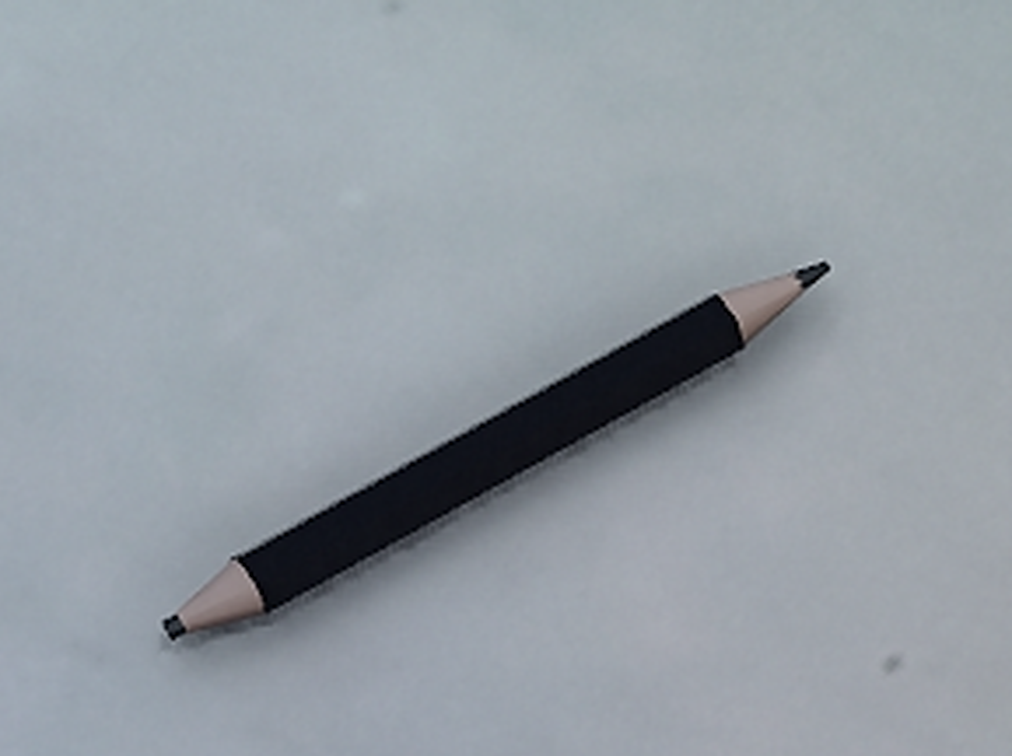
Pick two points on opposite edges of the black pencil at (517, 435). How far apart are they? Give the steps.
Actual size ≈ 8.1 cm
Opposite edges: (164, 632), (829, 263)
Apparent size = sqrt((829 - 164)^2 + (632 - 263)^2) = 761 px
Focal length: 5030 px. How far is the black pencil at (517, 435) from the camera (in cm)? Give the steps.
Distance = focal length * actual size / apparent size = 5030 * 8.1 / 761 = 53.5 cm
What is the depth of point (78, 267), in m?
0.531
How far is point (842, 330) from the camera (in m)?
0.536
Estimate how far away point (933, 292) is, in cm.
53.9
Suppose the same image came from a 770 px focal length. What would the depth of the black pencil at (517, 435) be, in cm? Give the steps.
Distance = focal length * actual size / apparent size = 770 * 8.1 / 761 = 8.2 cm
